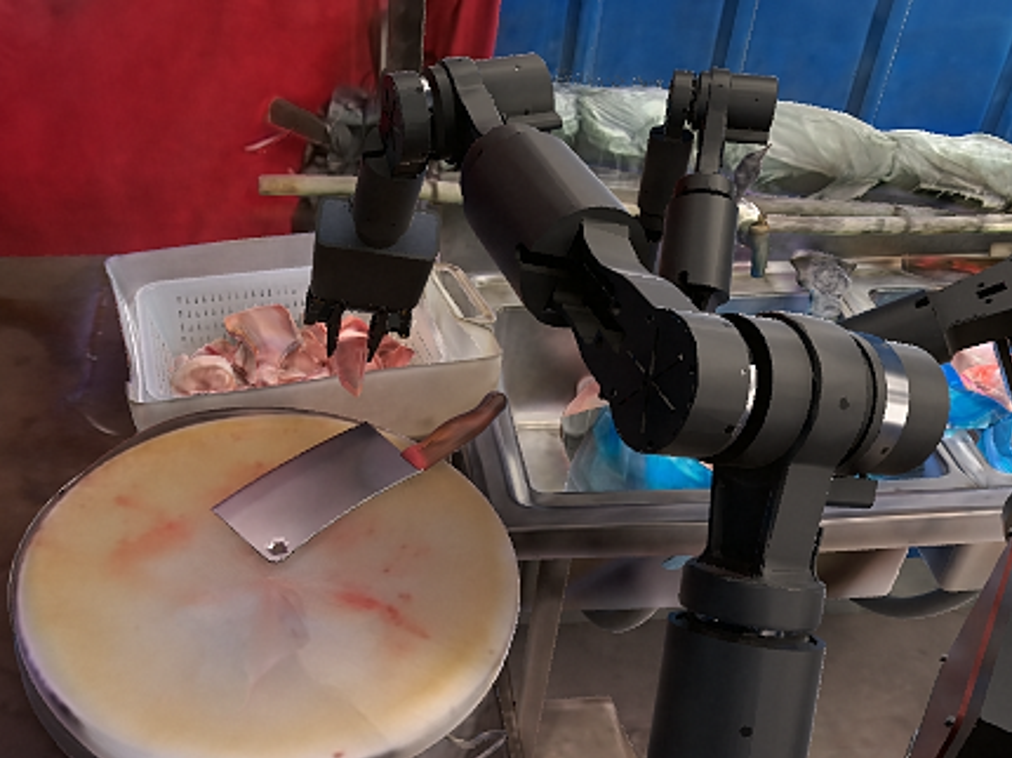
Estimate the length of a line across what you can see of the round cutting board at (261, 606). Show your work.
True size ~ 40.9 cm
Endpoints: (12, 606), (520, 606)
Size in pixels = 520 - 12 = 508 px
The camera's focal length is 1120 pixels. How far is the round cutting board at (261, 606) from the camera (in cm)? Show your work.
Depth = focal length * true size / size in pixels = 1120 * 40.9 / 508 = 90.2 cm
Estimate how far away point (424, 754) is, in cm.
93.6
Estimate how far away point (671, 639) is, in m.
0.535
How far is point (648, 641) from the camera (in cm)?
215.4
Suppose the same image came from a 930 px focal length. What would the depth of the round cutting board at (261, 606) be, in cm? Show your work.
Depth = focal length * true size / size in pixels = 930 * 40.9 / 508 = 74.9 cm
